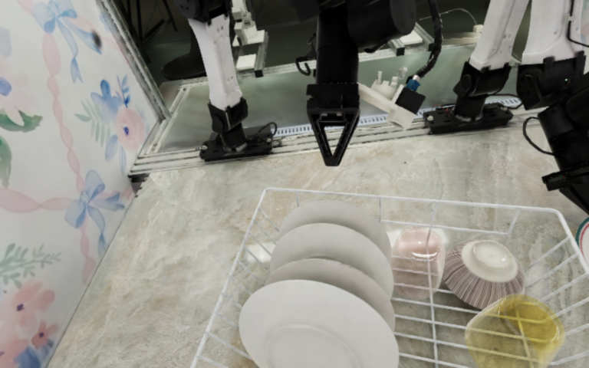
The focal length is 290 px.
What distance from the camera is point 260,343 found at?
347 millimetres

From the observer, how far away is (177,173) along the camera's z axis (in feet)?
2.587

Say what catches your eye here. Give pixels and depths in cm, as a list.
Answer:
- white wire dish rack [212,320]: 36.9 cm
- yellow clear glass [535,335]: 30.9 cm
- pink clear glass [415,259]: 38.6 cm

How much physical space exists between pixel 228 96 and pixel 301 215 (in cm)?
36.2

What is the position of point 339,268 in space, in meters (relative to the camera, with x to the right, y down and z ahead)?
(0.054, 0.101, 0.347)

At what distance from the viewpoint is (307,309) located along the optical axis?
1.029 feet

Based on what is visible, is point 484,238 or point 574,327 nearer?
point 574,327

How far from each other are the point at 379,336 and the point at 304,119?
26.74 inches

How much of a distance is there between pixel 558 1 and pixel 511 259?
0.398 meters

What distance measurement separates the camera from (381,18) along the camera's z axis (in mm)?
324

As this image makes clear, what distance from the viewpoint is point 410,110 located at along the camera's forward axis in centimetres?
37.4

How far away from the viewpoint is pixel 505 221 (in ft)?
1.774

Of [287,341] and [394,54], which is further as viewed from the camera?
[394,54]

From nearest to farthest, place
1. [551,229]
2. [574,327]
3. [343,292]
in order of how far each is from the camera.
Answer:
[343,292] → [574,327] → [551,229]

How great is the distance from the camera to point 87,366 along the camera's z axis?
0.465 metres

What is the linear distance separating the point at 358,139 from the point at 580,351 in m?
0.560

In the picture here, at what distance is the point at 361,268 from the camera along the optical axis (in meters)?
0.385

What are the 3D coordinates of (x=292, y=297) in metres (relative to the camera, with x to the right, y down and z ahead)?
(-0.002, 0.124, 0.320)
